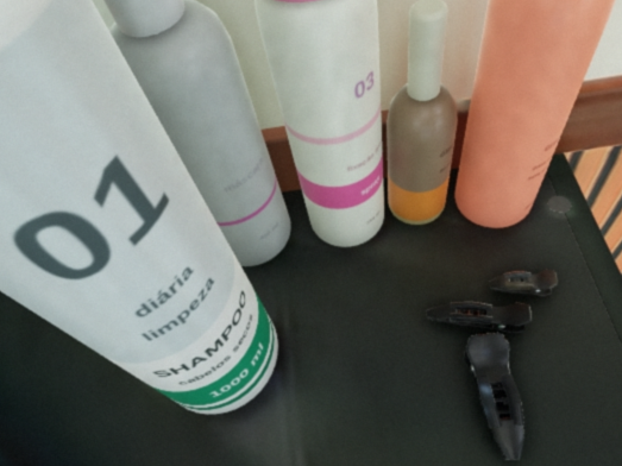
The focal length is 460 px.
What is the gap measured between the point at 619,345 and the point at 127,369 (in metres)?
0.24

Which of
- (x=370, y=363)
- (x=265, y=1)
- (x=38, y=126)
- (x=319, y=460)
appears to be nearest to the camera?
(x=38, y=126)

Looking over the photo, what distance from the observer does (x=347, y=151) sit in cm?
22.9

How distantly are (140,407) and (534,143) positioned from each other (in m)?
0.26

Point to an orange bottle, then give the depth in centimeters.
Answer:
(515,106), 21.4 centimeters

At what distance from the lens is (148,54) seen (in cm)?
18.1

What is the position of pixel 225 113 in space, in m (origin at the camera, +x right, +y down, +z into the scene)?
(-0.038, -0.053, 0.208)

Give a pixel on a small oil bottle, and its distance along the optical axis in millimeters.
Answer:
(416, 183), 268 millimeters

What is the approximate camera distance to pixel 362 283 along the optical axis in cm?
28.7

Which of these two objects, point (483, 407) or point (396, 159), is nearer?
point (483, 407)

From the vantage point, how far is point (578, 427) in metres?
0.23

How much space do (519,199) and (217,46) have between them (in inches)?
7.27

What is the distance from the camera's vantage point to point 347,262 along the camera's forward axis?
11.70 inches

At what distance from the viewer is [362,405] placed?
247 mm

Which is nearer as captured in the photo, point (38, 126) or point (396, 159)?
point (38, 126)

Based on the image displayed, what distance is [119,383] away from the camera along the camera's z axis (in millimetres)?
275

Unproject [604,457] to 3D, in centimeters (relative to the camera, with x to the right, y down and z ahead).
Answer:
(13.8, 10.6, 21.8)

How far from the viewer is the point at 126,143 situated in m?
0.12

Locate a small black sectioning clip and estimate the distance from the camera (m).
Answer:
(538,285), 0.260 m

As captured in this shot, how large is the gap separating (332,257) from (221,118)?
0.415ft
